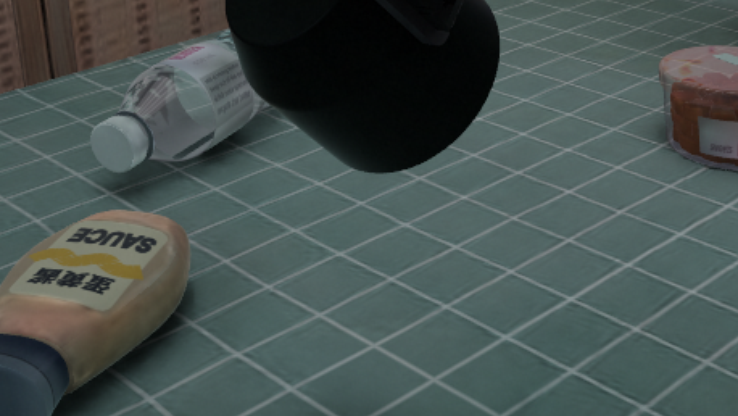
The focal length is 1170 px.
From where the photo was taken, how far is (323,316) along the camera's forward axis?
0.564m

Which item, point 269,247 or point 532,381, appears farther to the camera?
point 269,247

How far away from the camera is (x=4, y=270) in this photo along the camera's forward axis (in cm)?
61.5

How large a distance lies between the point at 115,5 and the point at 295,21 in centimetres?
72.9

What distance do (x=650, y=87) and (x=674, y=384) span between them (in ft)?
1.206

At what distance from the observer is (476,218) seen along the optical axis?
25.65 inches

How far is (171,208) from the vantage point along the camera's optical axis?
2.211 feet

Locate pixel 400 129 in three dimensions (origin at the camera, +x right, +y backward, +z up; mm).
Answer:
(10, -376, 25)

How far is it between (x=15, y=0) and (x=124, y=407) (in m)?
0.547

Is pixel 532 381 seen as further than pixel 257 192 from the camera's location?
No

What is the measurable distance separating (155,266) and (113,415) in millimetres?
74

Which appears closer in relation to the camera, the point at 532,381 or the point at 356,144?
the point at 356,144

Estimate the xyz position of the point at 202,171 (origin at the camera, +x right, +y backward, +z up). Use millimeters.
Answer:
(-101, -719, 22)

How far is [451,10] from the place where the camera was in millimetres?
344

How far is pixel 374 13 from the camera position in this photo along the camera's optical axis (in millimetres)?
349

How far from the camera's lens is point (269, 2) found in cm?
36.0

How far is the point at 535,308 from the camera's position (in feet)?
1.850
